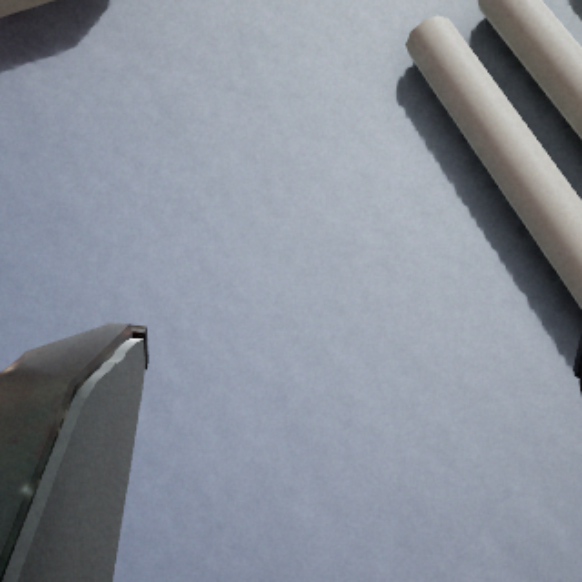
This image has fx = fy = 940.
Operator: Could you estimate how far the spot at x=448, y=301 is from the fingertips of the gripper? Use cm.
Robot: about 14.4 cm
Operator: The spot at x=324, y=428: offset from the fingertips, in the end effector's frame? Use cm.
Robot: left 0.4 cm / down 8.4 cm / forward 9.3 cm
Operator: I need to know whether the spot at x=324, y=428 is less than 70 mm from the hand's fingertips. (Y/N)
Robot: N
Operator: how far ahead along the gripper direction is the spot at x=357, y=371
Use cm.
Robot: about 10.7 cm
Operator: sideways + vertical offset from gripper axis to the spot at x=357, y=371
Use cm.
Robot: right 0.4 cm / down 7.6 cm
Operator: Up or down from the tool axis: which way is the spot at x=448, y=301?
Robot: down
